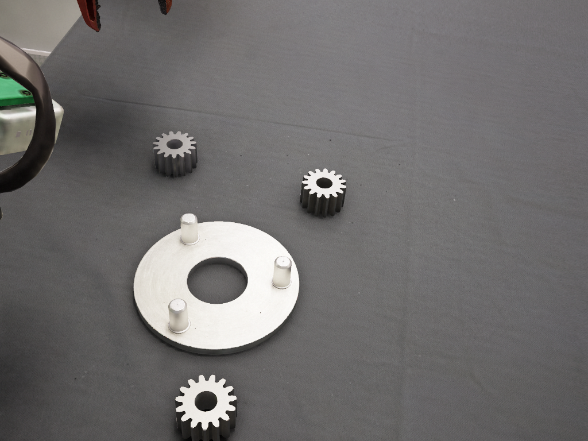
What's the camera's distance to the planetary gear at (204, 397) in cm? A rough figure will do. 46 cm
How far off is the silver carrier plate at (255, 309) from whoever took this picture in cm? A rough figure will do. 53 cm
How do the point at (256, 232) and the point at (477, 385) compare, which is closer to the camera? The point at (477, 385)
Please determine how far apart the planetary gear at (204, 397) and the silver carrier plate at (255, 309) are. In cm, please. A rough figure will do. 9 cm
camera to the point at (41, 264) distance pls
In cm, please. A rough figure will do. 56 cm
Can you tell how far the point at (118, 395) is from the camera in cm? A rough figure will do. 48 cm
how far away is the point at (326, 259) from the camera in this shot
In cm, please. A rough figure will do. 58 cm
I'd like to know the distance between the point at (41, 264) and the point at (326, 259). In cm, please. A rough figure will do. 24 cm
